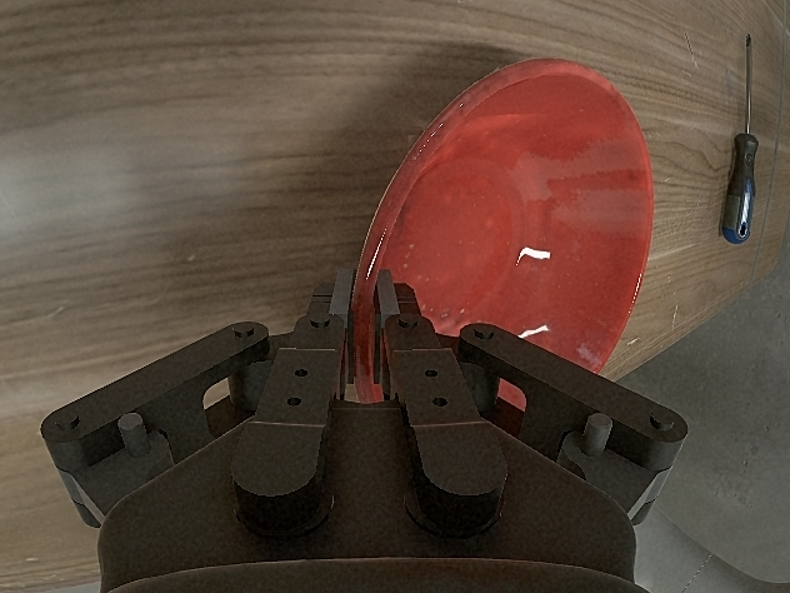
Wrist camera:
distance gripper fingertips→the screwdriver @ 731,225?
about 42.8 centimeters
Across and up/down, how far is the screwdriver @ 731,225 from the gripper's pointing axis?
36.8 centimeters right, then 2.7 centimeters down
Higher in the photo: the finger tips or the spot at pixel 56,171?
the spot at pixel 56,171
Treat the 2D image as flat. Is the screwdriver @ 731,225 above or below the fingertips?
above
